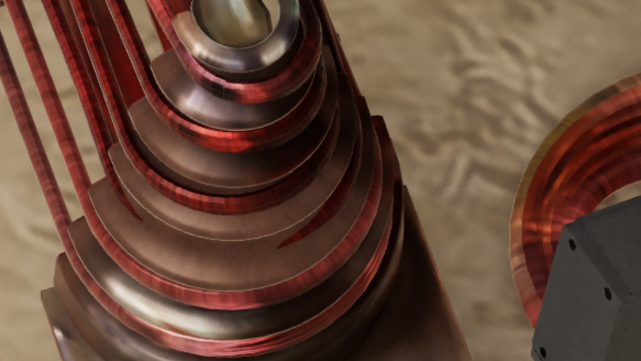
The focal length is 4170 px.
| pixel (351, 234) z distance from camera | 170cm |
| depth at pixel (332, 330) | 174cm |
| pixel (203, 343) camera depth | 171cm |
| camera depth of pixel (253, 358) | 173cm |
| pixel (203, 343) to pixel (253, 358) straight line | 3cm |
